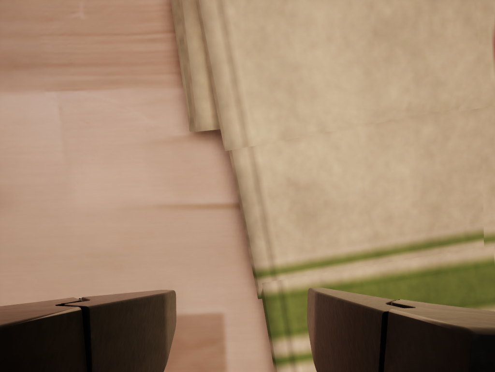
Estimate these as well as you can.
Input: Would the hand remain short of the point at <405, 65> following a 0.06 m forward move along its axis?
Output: No
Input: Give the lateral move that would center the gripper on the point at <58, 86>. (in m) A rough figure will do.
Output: Left: 0.07 m
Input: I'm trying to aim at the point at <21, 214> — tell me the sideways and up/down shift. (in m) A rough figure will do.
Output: Left: 0.08 m; up: 0.01 m
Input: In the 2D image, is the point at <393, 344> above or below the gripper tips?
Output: Below
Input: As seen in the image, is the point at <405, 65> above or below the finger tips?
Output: Above
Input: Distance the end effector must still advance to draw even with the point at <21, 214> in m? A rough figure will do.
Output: 0.05 m
